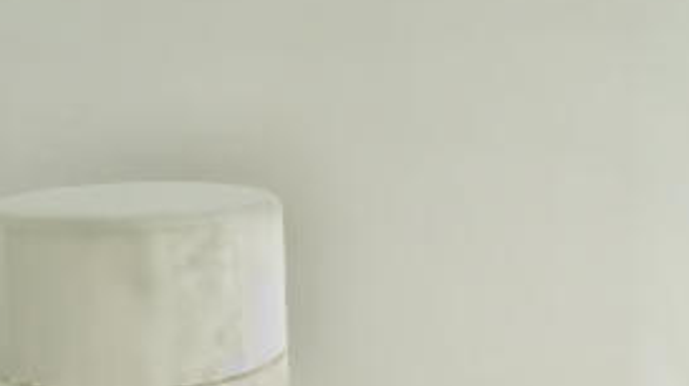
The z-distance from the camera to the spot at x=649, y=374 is 16.8 cm.
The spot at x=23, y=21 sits 16.6 cm from the camera.
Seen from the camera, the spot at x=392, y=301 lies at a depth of 16.9 cm.
